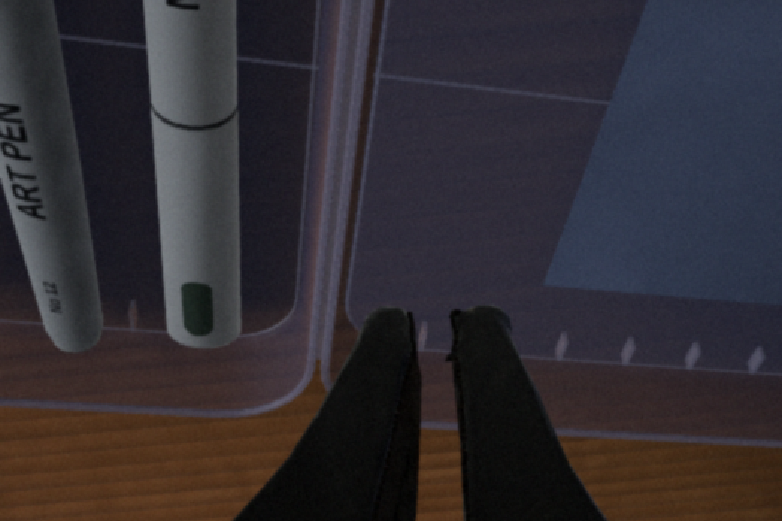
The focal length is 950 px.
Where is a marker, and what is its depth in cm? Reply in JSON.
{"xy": [206, 58], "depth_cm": 12.4}
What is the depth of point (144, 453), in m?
0.221
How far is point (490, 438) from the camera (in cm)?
8.5
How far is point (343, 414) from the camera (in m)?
0.088
